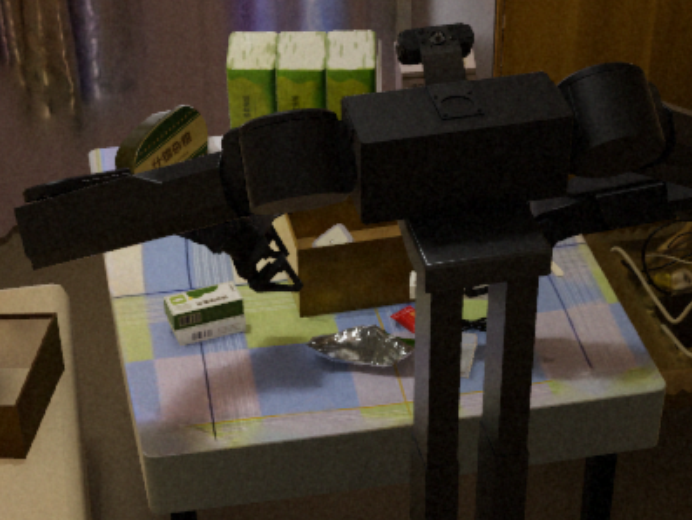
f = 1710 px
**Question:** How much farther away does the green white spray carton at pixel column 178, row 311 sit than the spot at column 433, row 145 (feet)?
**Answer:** 2.2 ft

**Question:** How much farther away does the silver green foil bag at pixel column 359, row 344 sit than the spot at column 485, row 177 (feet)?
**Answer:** 1.9 ft

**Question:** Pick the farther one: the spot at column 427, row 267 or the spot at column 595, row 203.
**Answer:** the spot at column 595, row 203

